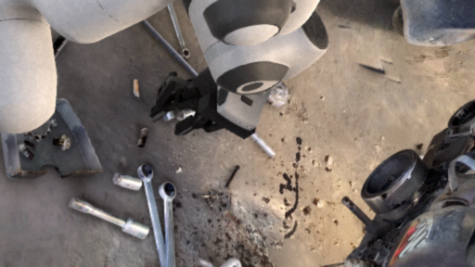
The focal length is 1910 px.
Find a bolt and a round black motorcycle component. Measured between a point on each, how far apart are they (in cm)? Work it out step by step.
Bolt: pixel (141, 140), depth ≈ 297.1 cm
Round black motorcycle component: pixel (390, 178), depth ≈ 288.0 cm
Offset across the image ≈ 38.4 cm
Depth offset = 297.1 - 288.0 = 9.1 cm
Total distance = √(offset across the image² + depth offset²) = √(38.4² + 9.1²) = 39.5 cm
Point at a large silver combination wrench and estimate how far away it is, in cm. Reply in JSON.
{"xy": [169, 207], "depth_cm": 296.2}
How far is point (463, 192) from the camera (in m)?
2.759
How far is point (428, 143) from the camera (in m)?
3.421
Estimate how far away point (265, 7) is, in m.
2.260
